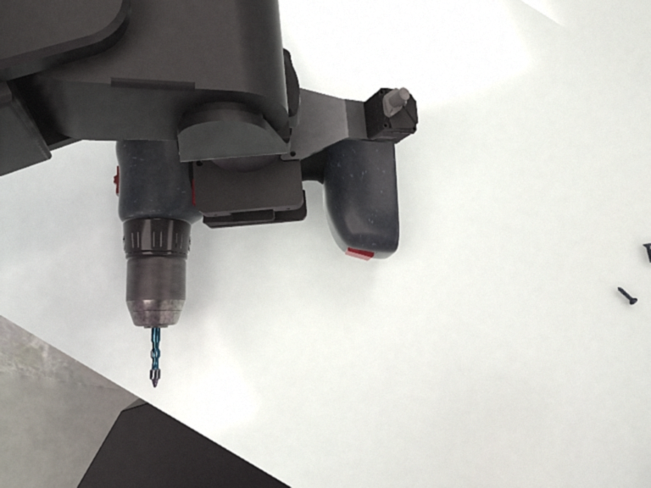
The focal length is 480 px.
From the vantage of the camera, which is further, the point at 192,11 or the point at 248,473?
the point at 248,473

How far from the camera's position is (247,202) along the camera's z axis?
0.954 ft

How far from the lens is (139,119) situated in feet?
0.67

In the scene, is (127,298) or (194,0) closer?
(194,0)

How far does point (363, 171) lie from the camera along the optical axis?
0.35 meters

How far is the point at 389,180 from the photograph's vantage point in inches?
13.67

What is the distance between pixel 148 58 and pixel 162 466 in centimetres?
83.1

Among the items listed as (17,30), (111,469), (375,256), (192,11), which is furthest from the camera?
(111,469)

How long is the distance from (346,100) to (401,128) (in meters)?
0.04

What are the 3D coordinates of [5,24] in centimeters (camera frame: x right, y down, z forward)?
(-10.2, -7.0, 15.4)

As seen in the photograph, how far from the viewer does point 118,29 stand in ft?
0.55

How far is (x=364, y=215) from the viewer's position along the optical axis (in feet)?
1.13

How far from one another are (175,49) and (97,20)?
2.8 cm

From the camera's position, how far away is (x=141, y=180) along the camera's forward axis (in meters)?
0.34

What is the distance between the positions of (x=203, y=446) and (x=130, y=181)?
64.8 cm

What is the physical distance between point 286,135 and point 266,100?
48 millimetres

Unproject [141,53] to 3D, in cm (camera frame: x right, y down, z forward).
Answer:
(-6.8, -7.0, 17.8)

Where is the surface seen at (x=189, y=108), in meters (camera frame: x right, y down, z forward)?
(-0.056, -0.056, 0.199)

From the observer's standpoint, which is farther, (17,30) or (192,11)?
(192,11)

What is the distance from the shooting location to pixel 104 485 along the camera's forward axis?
82.9cm

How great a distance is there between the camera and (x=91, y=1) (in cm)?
16.4

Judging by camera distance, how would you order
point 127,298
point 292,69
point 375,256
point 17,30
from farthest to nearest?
point 375,256 > point 127,298 > point 292,69 > point 17,30

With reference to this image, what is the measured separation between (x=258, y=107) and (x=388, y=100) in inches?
4.24
